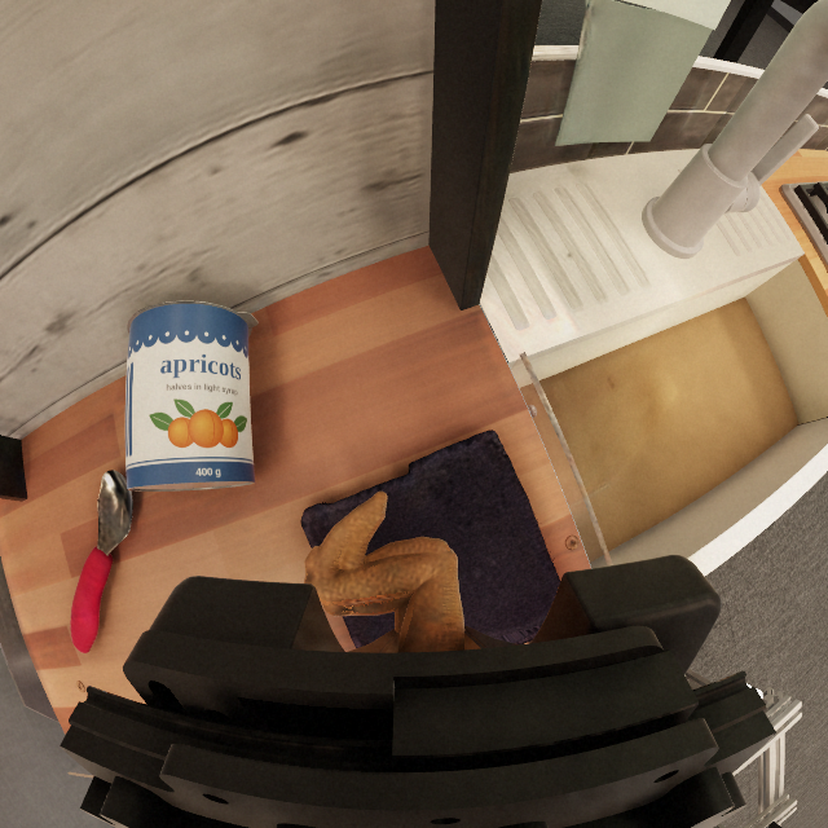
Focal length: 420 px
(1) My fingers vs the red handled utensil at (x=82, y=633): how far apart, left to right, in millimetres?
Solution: 207 millimetres to the left, more or less.
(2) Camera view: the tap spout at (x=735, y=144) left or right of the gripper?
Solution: Easy: right.
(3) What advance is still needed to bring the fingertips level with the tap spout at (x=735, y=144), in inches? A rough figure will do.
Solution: About 3 inches.
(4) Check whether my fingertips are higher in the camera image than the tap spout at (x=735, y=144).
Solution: No.
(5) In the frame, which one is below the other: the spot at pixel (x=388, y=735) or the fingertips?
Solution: In the frame, the spot at pixel (x=388, y=735) is below the fingertips.
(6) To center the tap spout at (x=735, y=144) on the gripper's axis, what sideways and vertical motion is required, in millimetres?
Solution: It's 162 millimetres to the right and 213 millimetres up.
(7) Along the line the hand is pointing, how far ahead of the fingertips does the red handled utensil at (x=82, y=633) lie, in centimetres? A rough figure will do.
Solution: 1 centimetre forward.
